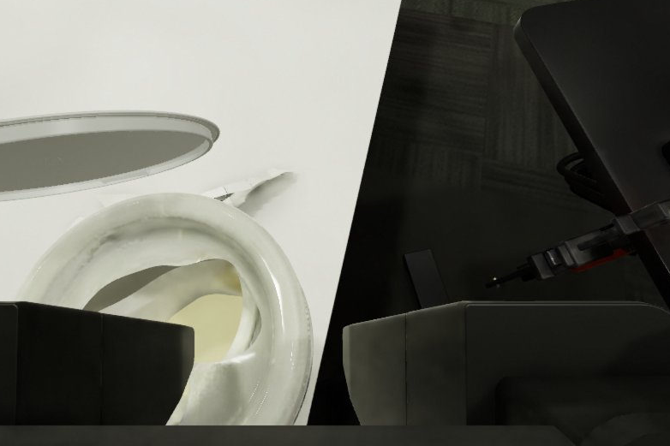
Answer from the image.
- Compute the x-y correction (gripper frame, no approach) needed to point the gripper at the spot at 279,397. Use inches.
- Right 0.1 inches / down 0.8 inches
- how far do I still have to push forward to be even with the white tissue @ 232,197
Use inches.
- 9.2 inches
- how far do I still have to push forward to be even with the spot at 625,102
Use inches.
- 7.8 inches
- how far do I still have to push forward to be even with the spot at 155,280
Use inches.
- 4.2 inches
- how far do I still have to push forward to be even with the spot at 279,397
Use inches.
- 0.4 inches
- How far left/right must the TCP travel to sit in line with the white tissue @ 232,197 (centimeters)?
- Left 4.1 centimeters
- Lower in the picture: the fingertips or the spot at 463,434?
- The spot at 463,434
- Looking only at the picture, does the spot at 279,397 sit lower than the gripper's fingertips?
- Yes
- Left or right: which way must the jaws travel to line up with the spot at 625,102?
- Right
